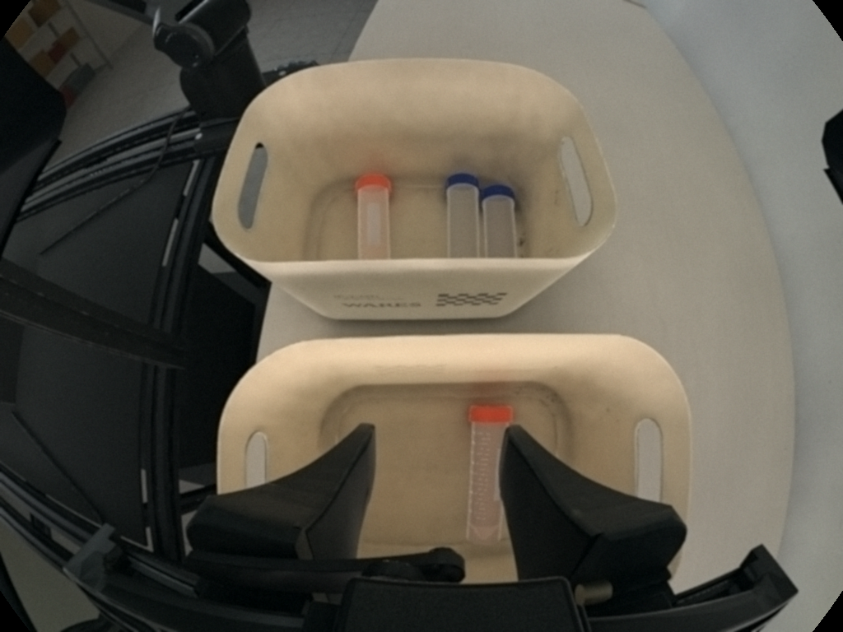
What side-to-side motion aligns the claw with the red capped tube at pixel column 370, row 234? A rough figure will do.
left by 0.06 m
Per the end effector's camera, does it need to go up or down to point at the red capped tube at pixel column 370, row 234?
up
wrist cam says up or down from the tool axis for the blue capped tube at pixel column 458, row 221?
up
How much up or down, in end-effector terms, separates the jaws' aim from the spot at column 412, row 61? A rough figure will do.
up by 0.21 m
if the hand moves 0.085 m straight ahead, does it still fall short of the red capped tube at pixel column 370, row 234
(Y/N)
Y
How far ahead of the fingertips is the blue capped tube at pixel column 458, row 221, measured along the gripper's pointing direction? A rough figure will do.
0.21 m
